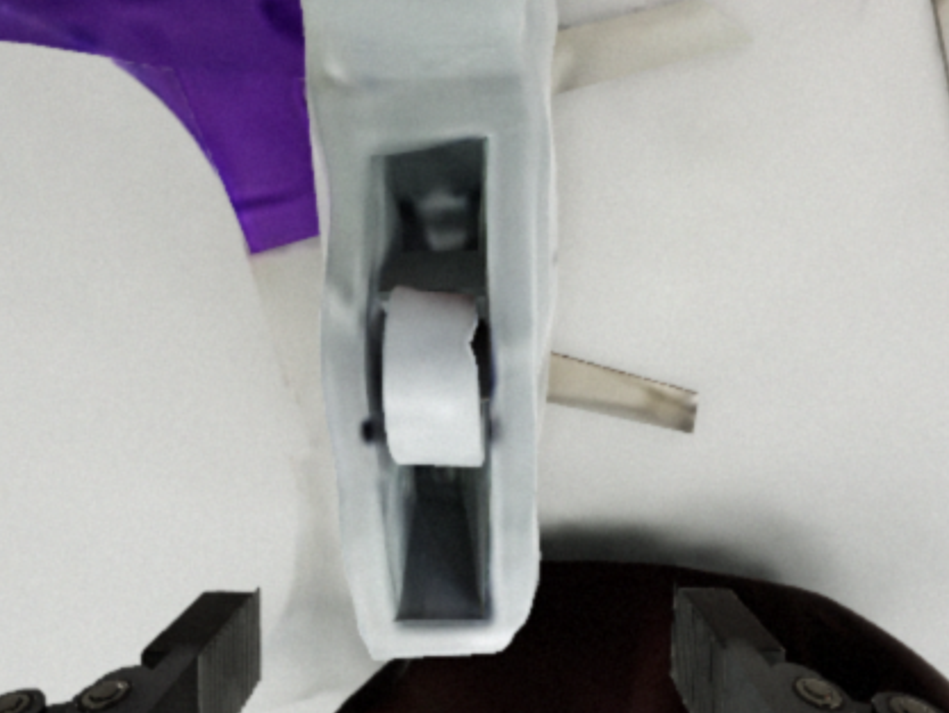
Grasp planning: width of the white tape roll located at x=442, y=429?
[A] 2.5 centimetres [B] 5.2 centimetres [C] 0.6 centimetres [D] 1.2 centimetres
A
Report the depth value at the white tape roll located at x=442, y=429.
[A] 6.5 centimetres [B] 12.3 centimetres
B
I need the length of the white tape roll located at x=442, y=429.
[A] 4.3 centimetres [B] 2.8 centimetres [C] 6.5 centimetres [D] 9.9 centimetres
A
